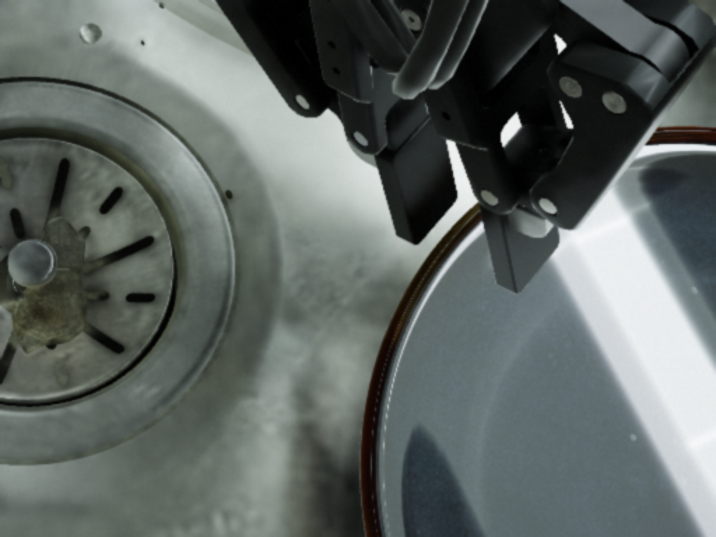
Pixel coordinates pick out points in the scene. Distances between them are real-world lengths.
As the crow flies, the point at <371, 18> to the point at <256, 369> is 18 centimeters.
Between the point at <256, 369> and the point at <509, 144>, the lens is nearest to the point at <509, 144>.
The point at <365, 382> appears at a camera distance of 37 centimeters.
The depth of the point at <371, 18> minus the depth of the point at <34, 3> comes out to -19 centimeters.
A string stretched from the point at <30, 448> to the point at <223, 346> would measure 6 centimeters.
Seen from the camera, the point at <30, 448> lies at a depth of 35 centimeters.
